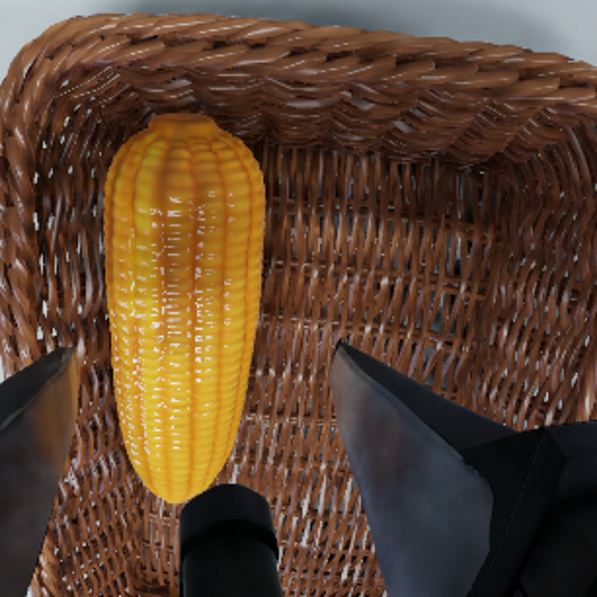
the orange yellow corn @ (209, 194) camera distance: 145 mm
3D distance between the spot at (377, 164) and the orange yellow corn @ (209, 194): 69 mm
the spot at (465, 371) camera range: 216 mm
the spot at (418, 133) depth estimate: 161 mm
the spot at (172, 334)-to-spot at (377, 164) depth gap: 32 mm
straight-line distance the spot at (172, 334) to the spot at (508, 30): 158 mm
the spot at (432, 395) camera depth: 104 mm
